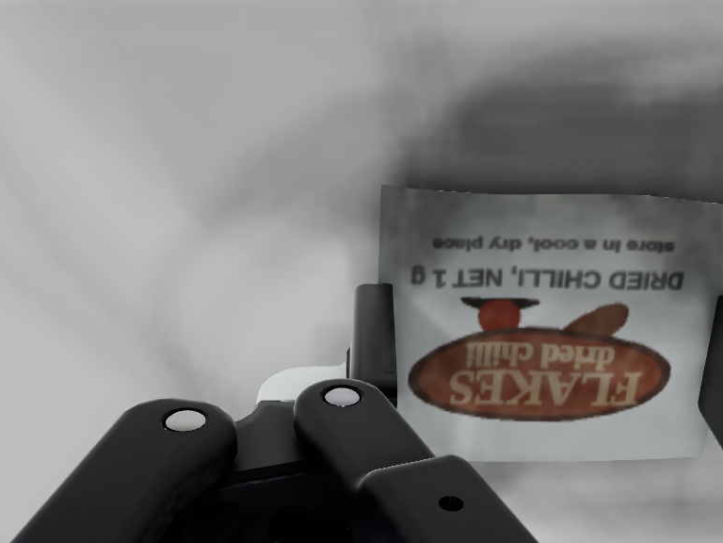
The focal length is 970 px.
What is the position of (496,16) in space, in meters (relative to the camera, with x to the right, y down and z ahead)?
(0.022, -0.042, 0.160)

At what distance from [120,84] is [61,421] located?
6.8cm

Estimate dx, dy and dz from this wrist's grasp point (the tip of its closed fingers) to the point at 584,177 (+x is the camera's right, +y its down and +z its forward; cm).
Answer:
(0.7, -2.7, 0.1)

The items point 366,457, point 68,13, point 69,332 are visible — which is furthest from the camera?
point 69,332

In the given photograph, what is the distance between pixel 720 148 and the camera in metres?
0.168

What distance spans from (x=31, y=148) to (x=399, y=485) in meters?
0.105

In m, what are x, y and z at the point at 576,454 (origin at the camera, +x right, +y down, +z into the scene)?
(0.039, 0.033, 0.172)

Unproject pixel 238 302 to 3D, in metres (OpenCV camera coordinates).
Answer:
(-0.023, 0.006, 0.181)

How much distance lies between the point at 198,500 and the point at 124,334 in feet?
0.254

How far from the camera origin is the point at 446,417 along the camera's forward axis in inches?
6.67

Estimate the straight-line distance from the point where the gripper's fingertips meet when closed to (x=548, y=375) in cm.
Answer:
0.8

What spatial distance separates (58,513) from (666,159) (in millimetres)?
118

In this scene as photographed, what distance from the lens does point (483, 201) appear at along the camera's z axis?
15.6 cm

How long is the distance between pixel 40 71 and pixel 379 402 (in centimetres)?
8.8

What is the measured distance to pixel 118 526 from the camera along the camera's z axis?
0.096 m

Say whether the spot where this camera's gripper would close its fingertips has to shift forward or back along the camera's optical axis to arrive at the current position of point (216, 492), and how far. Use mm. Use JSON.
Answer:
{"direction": "back", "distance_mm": 57}

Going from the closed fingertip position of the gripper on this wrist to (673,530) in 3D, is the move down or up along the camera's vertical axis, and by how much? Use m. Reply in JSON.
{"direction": "down", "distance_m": 0.044}

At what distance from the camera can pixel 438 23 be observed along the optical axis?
161mm

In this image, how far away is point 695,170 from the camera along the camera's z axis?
169 mm

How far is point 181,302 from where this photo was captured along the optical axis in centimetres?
18.1

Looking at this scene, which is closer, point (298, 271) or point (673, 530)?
point (298, 271)

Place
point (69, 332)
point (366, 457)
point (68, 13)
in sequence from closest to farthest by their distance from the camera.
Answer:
point (366, 457) < point (68, 13) < point (69, 332)

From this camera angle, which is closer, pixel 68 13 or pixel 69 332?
pixel 68 13

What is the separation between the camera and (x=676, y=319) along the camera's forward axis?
162mm

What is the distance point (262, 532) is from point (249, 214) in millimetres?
71

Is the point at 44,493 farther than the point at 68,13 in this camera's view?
Yes

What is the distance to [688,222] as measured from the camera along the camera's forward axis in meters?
0.156
